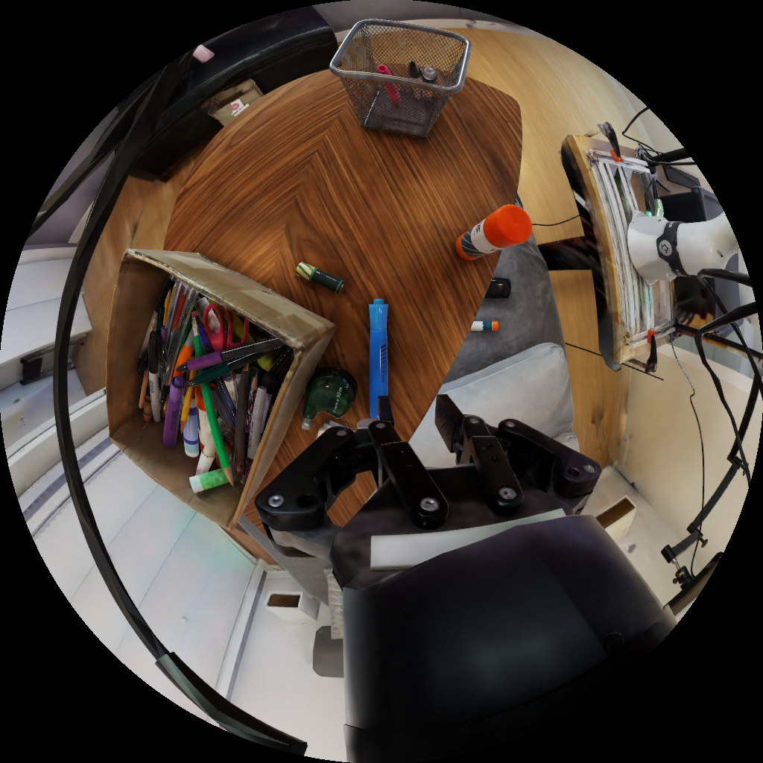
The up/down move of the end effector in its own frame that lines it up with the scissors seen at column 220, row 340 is 40 mm up.
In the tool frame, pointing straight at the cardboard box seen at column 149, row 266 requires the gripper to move up.
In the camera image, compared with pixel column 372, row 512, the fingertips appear higher.
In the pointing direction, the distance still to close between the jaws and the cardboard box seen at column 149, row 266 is 54 mm.
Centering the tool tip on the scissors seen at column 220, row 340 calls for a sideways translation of 163 mm left.
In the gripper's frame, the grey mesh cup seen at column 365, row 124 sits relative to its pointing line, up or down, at 259 mm up.
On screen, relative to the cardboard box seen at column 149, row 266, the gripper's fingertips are lower.
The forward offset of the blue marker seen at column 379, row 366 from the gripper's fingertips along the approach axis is 88 mm.
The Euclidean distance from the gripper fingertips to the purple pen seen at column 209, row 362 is 181 mm.
